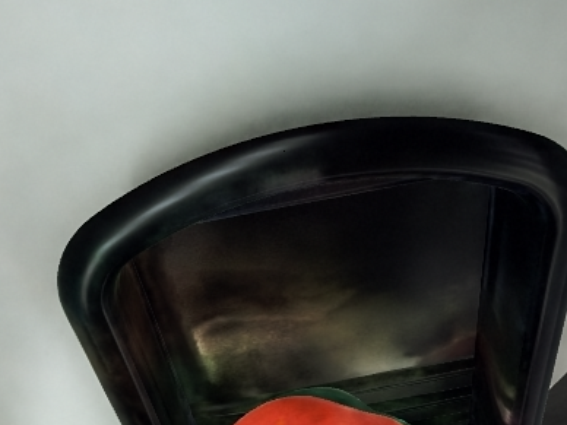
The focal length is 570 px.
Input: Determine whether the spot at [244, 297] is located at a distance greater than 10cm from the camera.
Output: yes
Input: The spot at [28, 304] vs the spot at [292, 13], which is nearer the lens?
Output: the spot at [292, 13]
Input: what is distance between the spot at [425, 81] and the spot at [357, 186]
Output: about 4cm
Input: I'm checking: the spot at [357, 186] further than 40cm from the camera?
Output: no
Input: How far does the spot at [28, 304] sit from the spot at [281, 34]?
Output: about 13cm
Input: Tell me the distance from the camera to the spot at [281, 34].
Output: about 16cm
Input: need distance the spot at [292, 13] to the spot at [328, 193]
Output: about 5cm
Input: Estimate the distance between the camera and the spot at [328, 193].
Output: about 16cm
